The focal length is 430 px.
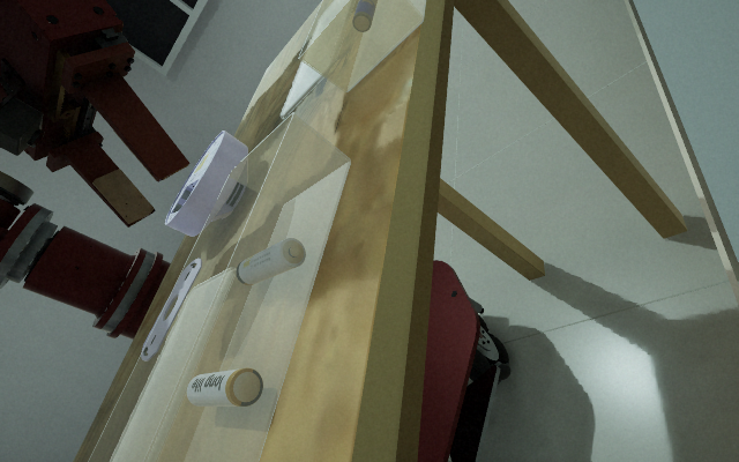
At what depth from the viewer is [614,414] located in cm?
71.2

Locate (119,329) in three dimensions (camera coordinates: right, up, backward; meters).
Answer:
(-0.365, -0.144, -0.627)

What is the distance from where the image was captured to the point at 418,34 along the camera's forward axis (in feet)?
0.800

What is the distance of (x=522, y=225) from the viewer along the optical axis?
1.072 meters

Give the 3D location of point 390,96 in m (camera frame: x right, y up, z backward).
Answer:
(0.011, 0.072, -0.229)

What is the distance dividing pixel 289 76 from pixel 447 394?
0.540 meters

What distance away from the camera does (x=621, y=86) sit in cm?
104.8

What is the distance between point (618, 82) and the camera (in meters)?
1.062

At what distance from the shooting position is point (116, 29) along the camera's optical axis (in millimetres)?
248

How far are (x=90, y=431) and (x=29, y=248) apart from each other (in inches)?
12.65

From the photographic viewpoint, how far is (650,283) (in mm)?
771

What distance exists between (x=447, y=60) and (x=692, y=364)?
0.631m

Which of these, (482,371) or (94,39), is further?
(482,371)

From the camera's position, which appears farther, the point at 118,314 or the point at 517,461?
the point at 517,461

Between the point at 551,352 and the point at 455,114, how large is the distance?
1003mm

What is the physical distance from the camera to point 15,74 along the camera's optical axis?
0.842 ft

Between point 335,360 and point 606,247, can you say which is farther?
point 606,247

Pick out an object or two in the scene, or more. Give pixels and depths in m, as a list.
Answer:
- clear plastic box (218,320): 0.152 m
